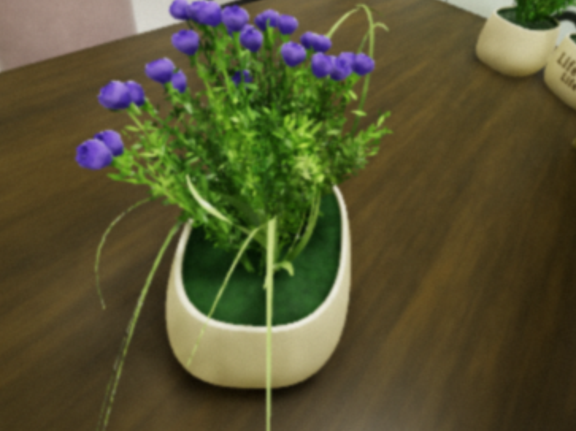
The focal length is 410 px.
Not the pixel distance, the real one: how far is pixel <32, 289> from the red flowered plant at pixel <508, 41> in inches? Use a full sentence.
The straight-line distance between pixel <32, 289> and the red flowered plant at pixel <508, 41> is 21.0 in.
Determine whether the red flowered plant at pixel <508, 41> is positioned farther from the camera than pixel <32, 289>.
yes
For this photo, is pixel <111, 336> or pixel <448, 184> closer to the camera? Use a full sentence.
Looking at pixel <111, 336> and pixel <448, 184>, what sits nearer the lens is pixel <111, 336>.
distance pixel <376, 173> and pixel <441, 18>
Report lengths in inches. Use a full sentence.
The direct distance between pixel <376, 173> and pixel <441, 18> works out to 17.1 in.
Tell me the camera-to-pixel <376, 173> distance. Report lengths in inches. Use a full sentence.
Pixel <376, 173> lies at roughly 13.7 in from the camera.
